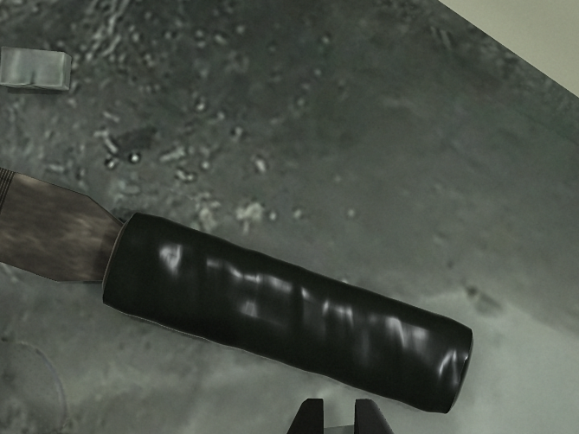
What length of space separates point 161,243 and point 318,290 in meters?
0.039

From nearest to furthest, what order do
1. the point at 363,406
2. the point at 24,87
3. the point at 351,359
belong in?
the point at 363,406 → the point at 351,359 → the point at 24,87

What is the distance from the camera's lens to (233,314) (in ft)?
0.477

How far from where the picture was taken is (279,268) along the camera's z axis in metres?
0.147

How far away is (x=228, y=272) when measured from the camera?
0.479ft

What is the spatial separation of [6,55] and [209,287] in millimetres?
83

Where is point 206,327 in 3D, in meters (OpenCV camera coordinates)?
(-0.020, 0.026, 0.147)

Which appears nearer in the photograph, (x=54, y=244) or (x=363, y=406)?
(x=363, y=406)

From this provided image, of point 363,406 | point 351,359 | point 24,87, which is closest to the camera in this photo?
point 363,406

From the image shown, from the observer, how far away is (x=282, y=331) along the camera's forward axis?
145 mm

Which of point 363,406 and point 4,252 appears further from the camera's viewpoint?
point 4,252

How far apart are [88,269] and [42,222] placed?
0.057 feet

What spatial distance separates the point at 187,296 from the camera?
0.480ft

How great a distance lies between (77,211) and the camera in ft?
0.526

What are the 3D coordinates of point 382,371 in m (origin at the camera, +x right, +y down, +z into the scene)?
(0.021, 0.035, 0.144)

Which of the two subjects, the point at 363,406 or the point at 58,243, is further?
the point at 58,243

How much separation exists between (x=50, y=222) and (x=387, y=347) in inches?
3.56

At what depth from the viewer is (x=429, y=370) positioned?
14.2 centimetres

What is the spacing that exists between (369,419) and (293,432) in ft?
0.040

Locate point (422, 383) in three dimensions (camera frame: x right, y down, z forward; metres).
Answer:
(0.030, 0.038, 0.142)

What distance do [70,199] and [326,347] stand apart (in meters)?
0.076

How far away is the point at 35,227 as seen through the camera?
161 millimetres

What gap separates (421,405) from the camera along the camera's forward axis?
0.472 ft
